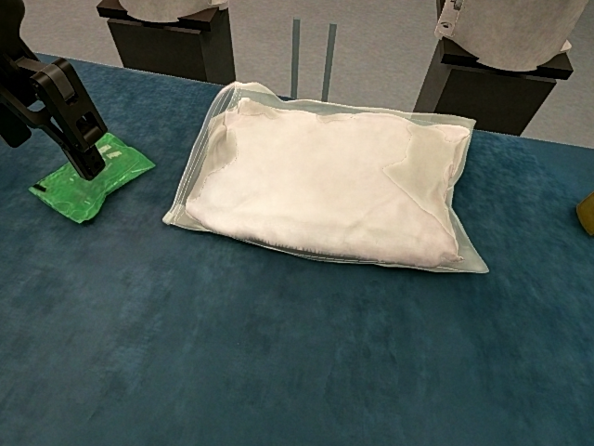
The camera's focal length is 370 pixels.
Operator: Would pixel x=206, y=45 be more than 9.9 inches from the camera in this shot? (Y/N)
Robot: Y.
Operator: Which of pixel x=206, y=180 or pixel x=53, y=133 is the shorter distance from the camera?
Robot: Pixel x=53, y=133.
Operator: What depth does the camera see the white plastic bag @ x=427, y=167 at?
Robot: 13.6 inches.
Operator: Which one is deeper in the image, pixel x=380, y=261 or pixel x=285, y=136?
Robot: Pixel x=285, y=136.
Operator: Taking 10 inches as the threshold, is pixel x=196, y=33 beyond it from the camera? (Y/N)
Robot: Y.
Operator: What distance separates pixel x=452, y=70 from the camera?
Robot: 20.3 inches.
